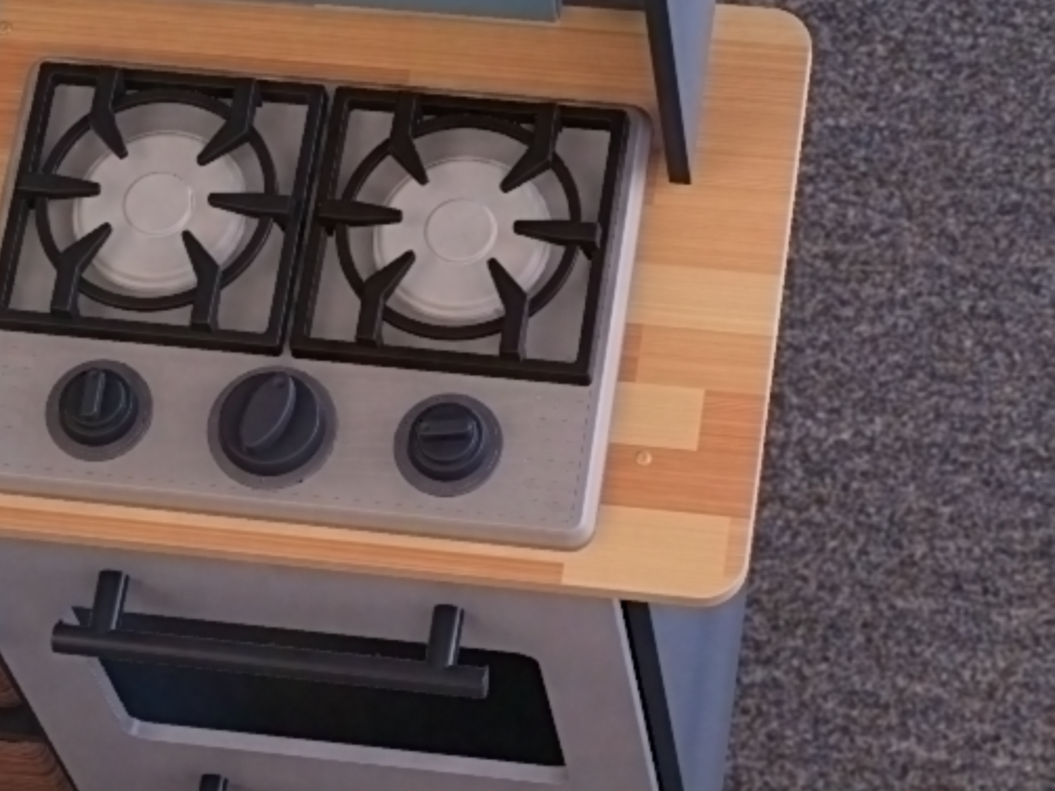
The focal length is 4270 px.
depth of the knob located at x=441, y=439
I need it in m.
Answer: approximately 1.87 m
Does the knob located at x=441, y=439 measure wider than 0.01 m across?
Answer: yes
